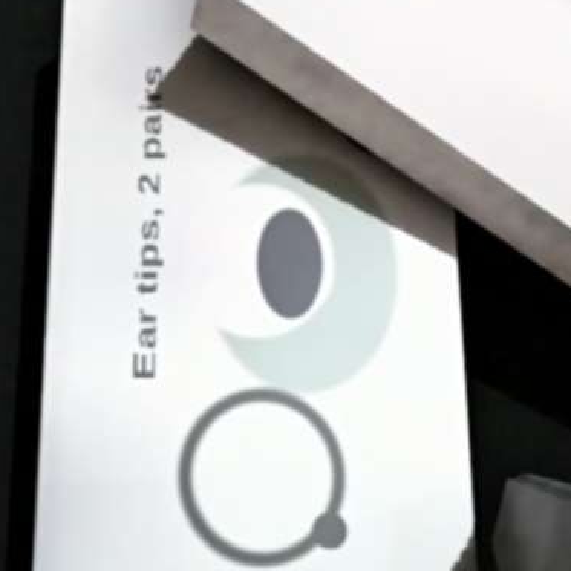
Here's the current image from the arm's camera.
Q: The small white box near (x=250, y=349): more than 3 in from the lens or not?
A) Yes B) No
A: A
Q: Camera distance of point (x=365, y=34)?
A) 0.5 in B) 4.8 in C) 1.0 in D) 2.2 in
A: B
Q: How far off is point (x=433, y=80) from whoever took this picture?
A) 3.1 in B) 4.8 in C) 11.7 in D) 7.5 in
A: B
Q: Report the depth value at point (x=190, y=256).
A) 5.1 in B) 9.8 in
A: A
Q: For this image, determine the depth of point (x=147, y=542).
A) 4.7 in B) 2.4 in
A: A
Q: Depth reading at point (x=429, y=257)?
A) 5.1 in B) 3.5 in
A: A
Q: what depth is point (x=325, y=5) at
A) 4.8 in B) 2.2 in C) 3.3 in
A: A
